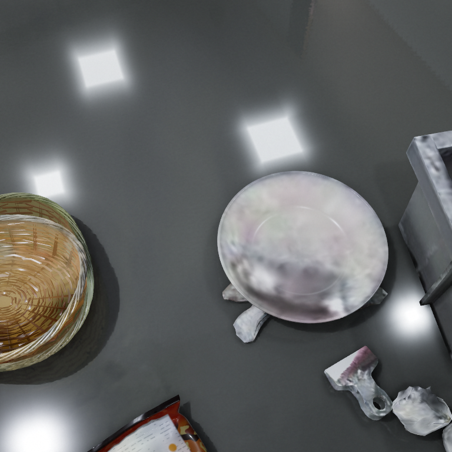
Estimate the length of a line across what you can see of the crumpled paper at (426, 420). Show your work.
True size ≈ 4.9 cm
Edge pixels: (410, 432), (447, 406)
Size in the image = sqrt((447 - 410)^2 + (432 - 406)^2) = 45 px
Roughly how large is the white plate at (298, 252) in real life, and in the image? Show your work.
True size ≈ 21.4 cm
Edge pixels: (225, 208), (380, 285)
Size in the image = sqrt((380 - 225)^2 + (285 - 208)^2) = 173 px
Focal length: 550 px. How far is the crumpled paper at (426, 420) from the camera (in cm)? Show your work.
Distance = focal length * true size / size in the image = 550 * 4.9 / 45 = 59.9 cm
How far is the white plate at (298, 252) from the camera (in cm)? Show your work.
Distance = focal length * true size / size in the image = 550 * 21.4 / 173 = 68.0 cm
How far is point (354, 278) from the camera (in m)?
0.691
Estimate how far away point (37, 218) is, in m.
0.665
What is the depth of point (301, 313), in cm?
65.4
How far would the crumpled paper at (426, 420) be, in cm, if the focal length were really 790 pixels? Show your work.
Distance = focal length * true size / size in the image = 790 * 4.9 / 45 = 86.0 cm
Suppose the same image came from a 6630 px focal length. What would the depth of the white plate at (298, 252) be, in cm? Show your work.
Distance = focal length * true size / size in the image = 6630 * 21.4 / 173 = 820.1 cm
